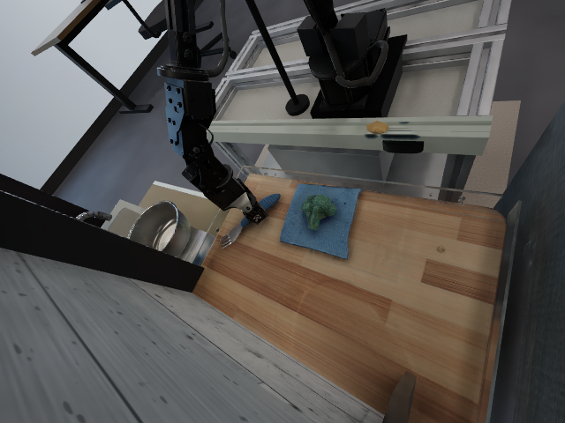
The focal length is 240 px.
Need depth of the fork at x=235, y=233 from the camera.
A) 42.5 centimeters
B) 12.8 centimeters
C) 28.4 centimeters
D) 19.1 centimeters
A
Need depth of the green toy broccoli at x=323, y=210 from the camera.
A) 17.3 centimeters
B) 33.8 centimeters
B
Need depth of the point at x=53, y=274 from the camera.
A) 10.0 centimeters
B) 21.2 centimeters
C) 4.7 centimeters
B
